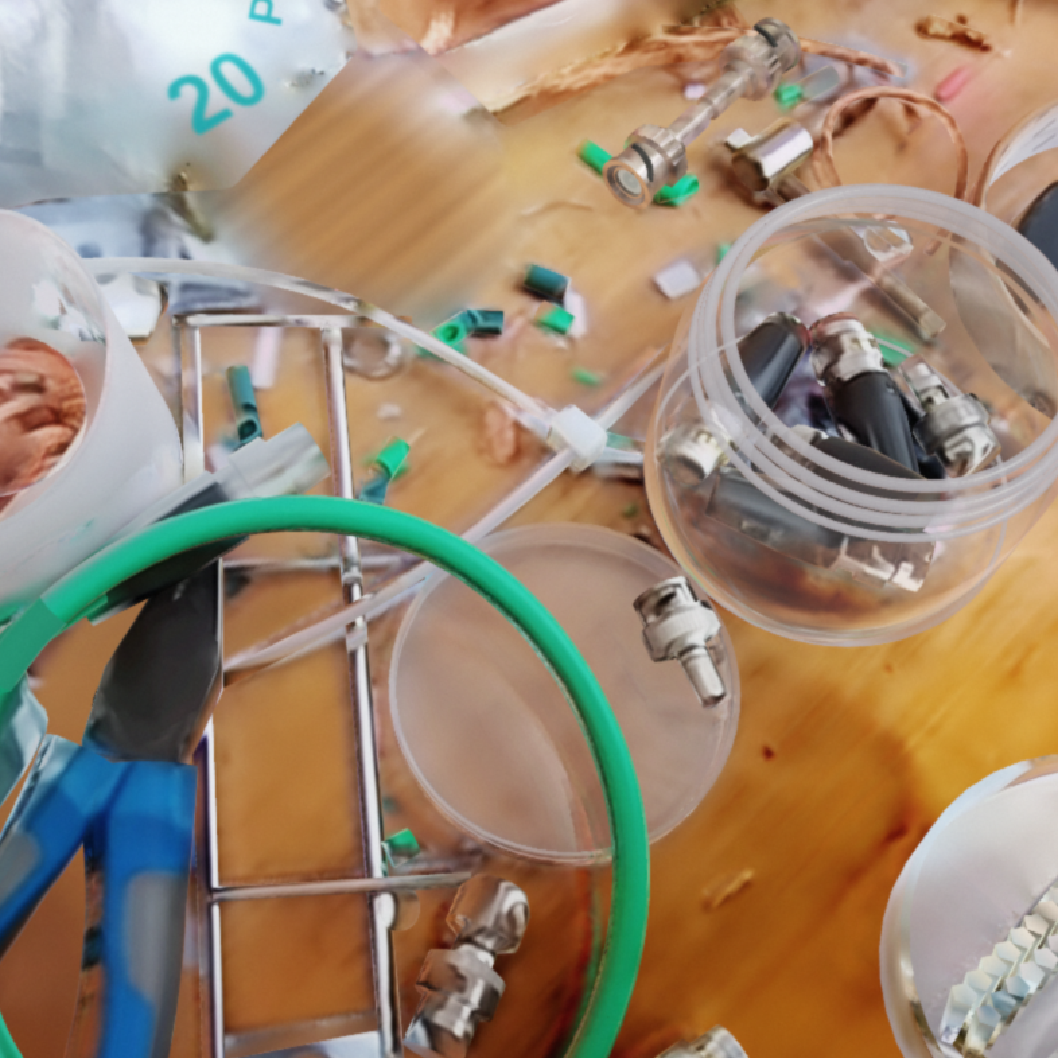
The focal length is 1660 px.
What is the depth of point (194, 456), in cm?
33.2
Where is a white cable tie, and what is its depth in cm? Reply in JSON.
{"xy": [132, 298], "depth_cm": 34.6}
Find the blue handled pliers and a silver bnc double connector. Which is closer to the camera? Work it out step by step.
Blue handled pliers: at (115, 792), depth ≈ 28.2 cm
Silver bnc double connector: at (658, 147), depth ≈ 35.4 cm
Comparison: 28.2 < 35.4
Closer to the camera: blue handled pliers
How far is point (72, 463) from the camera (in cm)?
28.5
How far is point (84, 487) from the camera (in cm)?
29.1
